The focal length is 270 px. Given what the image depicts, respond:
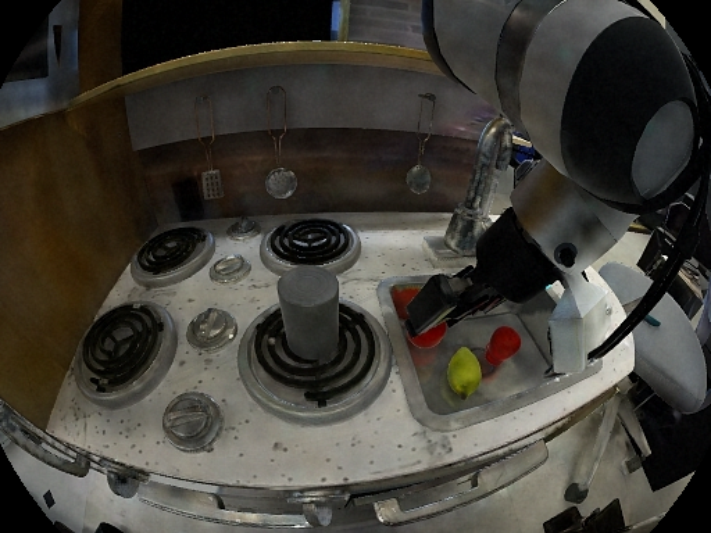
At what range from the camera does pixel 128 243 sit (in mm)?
306

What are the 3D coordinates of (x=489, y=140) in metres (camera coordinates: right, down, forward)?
(0.151, -0.142, 0.261)

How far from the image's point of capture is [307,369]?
0.645 feet

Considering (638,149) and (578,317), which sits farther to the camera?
(578,317)

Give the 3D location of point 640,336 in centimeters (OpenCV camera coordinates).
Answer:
(61.3, 15.1, 34.3)

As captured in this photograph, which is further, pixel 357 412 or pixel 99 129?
pixel 99 129

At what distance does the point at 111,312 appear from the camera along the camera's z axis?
8.39 inches

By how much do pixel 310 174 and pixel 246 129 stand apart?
0.121m

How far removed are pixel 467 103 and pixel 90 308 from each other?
579 millimetres

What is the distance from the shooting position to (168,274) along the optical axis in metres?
0.280

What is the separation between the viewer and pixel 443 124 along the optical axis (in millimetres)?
352

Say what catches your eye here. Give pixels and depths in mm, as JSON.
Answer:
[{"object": "grey cylinder", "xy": [313, 335], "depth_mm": 185}, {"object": "yellow green lemon toy", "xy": [464, 385], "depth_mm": 250}, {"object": "hanging utensil", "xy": [275, 179], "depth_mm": 342}, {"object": "round grey utensil", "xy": [415, 175], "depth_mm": 363}, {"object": "faucet", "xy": [504, 133], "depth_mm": 288}]

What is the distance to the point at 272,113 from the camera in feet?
1.028

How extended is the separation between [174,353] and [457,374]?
282 mm

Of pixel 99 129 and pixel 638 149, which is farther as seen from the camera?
pixel 99 129

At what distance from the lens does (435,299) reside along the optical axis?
212mm

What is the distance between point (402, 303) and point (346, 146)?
0.792 ft

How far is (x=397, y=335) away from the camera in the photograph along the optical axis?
0.249 metres
